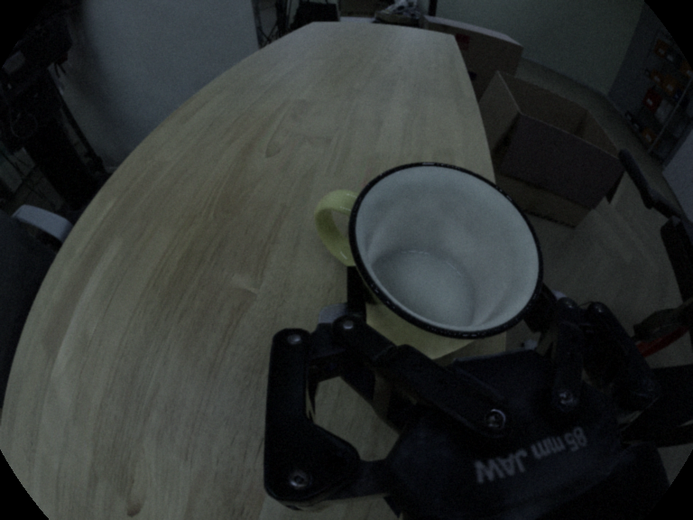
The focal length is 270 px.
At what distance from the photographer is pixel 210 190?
0.828ft

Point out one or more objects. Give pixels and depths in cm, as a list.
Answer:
- yellow mug (436, 236): 18.2 cm

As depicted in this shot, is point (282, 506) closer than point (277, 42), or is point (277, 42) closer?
point (282, 506)

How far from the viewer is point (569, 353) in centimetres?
6.6

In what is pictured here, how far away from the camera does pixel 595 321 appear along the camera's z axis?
84 millimetres

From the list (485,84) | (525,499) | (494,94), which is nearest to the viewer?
(525,499)

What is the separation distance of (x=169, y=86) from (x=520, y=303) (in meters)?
1.483

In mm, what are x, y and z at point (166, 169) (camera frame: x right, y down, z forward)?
(-228, -115, 279)

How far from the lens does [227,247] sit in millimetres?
215

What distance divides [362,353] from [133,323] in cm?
21.1

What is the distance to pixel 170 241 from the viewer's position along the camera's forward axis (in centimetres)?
22.0

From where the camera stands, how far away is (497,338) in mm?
173

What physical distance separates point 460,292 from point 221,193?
23.6 centimetres

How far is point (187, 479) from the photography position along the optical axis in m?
0.120

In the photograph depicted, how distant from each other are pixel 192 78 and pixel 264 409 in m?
1.553

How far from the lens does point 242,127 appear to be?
0.314m

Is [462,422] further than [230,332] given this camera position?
No

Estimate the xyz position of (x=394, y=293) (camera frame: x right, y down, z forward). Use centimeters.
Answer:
(3.3, 2.3, 18.1)
